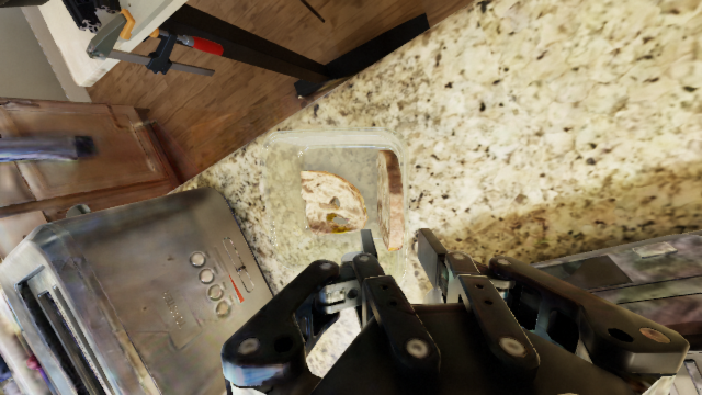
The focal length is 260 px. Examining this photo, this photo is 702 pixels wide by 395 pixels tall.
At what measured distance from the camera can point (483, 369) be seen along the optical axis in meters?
0.068

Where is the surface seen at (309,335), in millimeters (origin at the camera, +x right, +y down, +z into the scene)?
(-16, 54, 100)

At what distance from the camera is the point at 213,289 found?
322 mm

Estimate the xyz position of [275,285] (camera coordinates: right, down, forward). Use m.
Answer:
(-0.121, 0.142, 0.411)

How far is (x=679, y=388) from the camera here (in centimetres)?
17.0

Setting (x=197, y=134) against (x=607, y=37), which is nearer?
(x=607, y=37)

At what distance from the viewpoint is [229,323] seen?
326mm

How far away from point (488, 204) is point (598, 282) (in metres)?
0.101

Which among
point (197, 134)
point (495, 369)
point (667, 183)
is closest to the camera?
point (495, 369)

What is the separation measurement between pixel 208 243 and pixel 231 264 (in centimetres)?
4.4

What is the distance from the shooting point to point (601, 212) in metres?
0.232

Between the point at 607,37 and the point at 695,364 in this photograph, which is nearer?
the point at 695,364

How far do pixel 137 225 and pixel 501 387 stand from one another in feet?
1.140

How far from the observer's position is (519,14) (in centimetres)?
21.9

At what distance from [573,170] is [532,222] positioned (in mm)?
58

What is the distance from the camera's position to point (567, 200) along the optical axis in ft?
0.783

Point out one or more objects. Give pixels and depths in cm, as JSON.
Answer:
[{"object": "wooden cabinet door", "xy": [121, 147], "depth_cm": 149.5}]

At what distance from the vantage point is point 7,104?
1.158 metres
